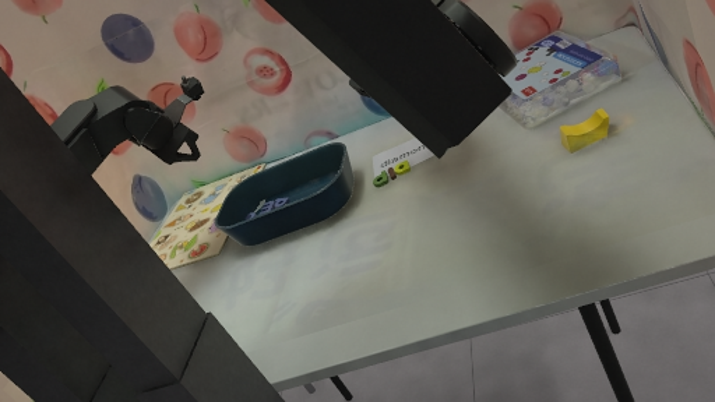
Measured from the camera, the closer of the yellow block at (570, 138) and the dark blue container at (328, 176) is the yellow block.
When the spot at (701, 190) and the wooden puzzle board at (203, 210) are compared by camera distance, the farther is the wooden puzzle board at (203, 210).
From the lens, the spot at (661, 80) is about 87.2 cm away.
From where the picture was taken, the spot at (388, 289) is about 78.9 cm away.
